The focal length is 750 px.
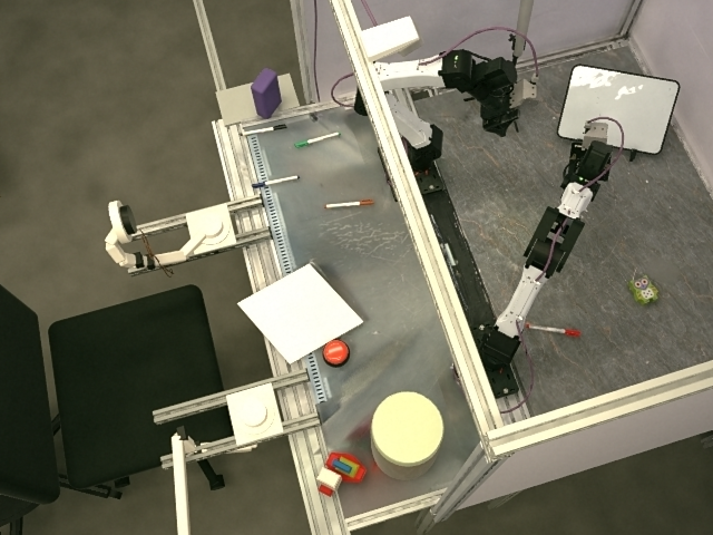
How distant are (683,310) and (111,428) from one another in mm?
1614

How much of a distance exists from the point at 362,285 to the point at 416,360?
0.831 feet

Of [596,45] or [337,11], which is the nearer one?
[337,11]

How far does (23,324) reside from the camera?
2.12 metres

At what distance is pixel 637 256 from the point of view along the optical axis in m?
2.06

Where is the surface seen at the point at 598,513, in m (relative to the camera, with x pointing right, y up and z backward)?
(0.814, -0.825, -2.522)

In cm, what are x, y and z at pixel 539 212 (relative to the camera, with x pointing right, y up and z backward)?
(51.9, 15.6, -212.5)

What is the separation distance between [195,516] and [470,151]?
1.52 metres

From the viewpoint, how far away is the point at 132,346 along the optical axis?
88.31 inches

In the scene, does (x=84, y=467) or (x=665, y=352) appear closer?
(x=665, y=352)

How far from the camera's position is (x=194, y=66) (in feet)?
10.83

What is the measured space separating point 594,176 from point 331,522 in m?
1.06

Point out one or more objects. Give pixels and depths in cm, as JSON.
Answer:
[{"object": "whiteboard", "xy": [613, 99], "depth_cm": 213.7}, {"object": "purple block", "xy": [262, 93], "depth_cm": 213.8}, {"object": "toy brick boat", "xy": [337, 461], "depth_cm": 180.2}, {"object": "red button", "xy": [331, 353], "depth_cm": 194.1}, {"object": "green owl toy block", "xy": [648, 290], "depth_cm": 200.0}, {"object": "flat white square panel", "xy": [280, 307], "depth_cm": 202.2}]

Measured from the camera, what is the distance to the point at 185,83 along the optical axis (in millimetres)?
3268

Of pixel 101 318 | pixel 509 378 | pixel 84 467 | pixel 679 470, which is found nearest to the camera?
pixel 509 378

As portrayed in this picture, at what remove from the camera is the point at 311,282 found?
2045 mm

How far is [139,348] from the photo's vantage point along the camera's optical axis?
2240 millimetres

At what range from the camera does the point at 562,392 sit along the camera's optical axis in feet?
6.30
